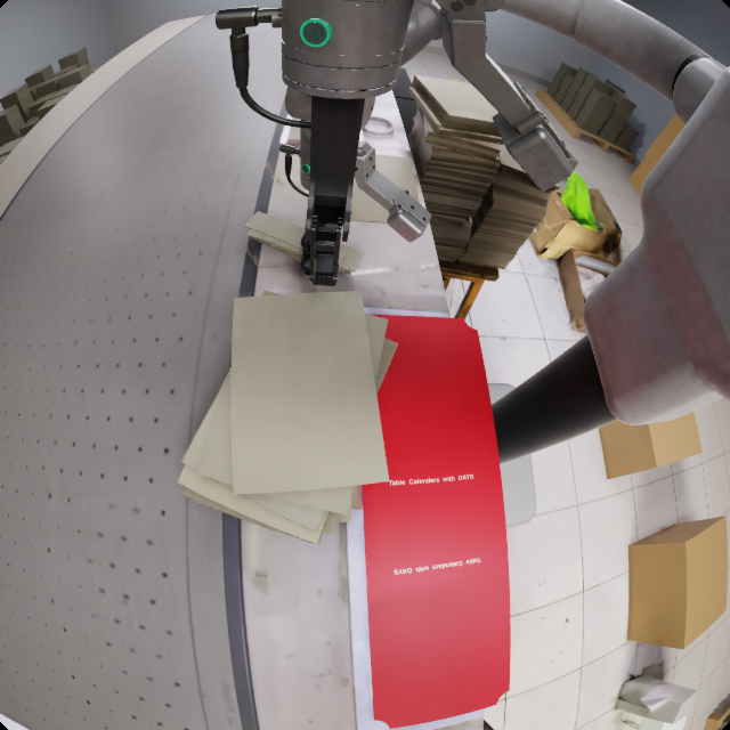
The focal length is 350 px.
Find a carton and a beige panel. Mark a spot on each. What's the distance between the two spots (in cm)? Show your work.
Carton: at (682, 574), depth ≈ 82.2 cm
Beige panel: at (299, 439), depth ≈ 35.0 cm
Offset in the image plane ≈ 155.9 cm
Depth offset = 82.2 − 35.0 = 47.2 cm
Straight-line distance = √(offset in the image plane² + depth offset²) = √(155.9² + 47.2²) = 162.9 cm
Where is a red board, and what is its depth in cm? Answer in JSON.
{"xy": [467, 642], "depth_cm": 33.7}
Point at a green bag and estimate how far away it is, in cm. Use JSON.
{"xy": [582, 216], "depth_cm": 146.3}
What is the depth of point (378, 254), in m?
0.56
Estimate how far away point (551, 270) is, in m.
1.75
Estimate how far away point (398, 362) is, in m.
0.48
